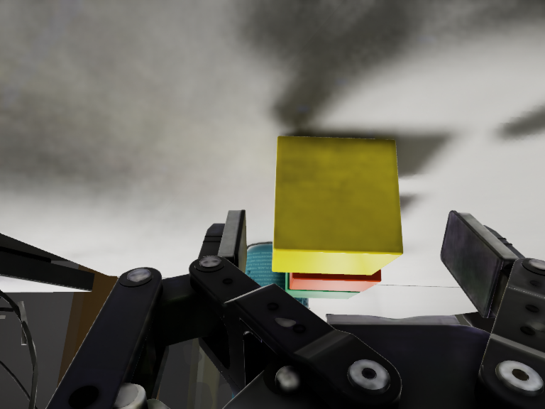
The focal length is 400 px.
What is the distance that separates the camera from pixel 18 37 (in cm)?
11.8

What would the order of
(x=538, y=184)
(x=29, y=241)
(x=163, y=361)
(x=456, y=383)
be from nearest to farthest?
(x=456, y=383), (x=163, y=361), (x=538, y=184), (x=29, y=241)

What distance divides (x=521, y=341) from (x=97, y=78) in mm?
140

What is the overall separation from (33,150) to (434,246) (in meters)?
0.309

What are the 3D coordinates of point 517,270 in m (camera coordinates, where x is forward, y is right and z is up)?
(0.111, 0.067, -0.018)

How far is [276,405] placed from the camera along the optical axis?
0.232 ft

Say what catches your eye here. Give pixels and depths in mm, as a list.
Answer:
- yellow block (362, 228): 156 mm

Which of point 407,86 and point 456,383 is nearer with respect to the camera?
point 456,383

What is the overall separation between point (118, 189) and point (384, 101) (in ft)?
0.540

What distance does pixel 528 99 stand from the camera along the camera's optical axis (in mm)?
139

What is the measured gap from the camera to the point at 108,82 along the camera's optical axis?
0.452ft

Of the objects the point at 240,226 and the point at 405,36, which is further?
the point at 240,226

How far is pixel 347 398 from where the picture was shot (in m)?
0.064

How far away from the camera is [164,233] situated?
338 mm

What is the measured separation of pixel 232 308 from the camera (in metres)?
0.092

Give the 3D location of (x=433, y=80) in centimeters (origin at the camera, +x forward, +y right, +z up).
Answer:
(13.1, 5.2, 4.0)

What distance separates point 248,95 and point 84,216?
209 mm

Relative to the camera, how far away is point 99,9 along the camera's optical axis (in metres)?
0.107
